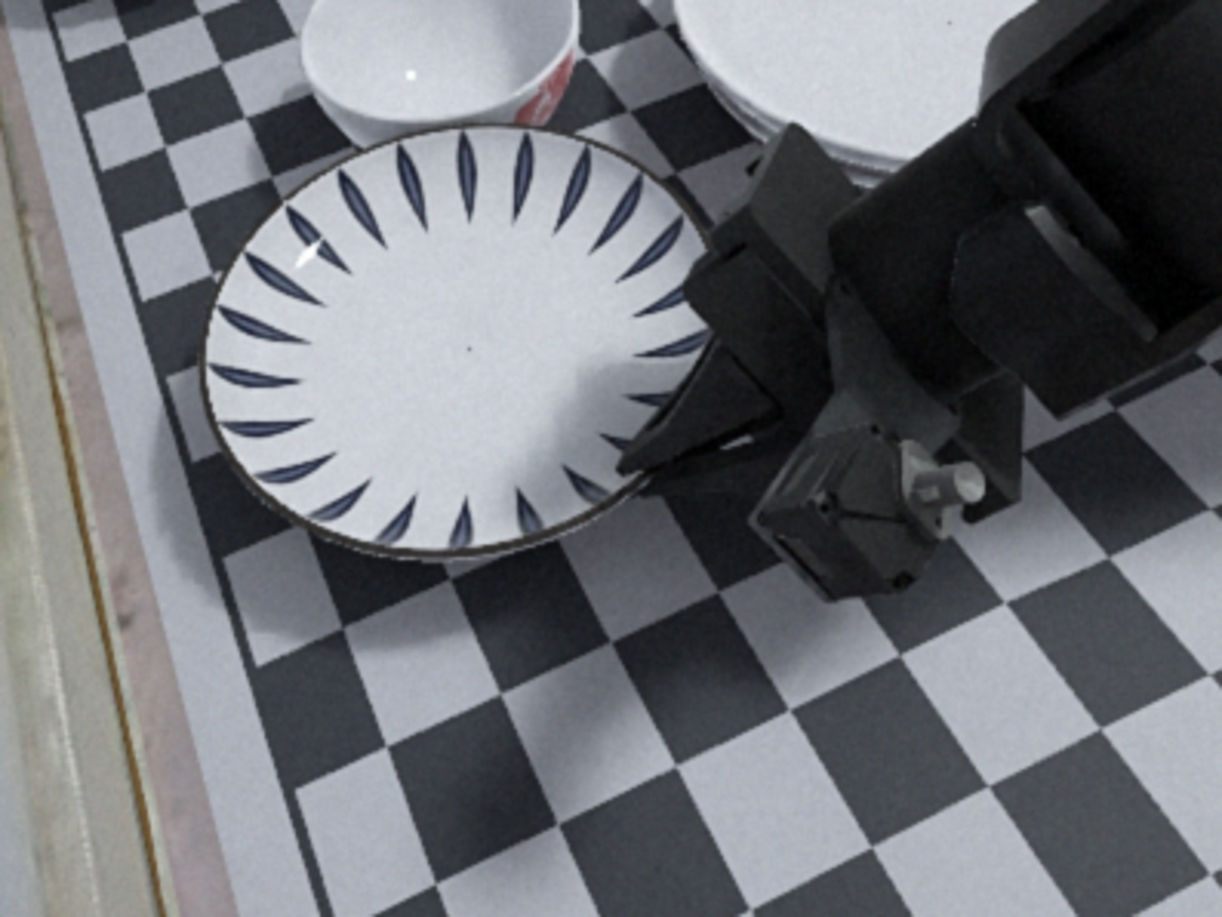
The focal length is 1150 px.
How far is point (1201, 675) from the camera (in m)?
0.349
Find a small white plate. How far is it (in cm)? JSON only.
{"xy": [386, 376], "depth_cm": 40.4}
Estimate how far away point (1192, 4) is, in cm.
21.9
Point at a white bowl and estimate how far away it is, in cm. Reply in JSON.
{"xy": [395, 7], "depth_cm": 51.7}
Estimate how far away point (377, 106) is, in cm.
51.2
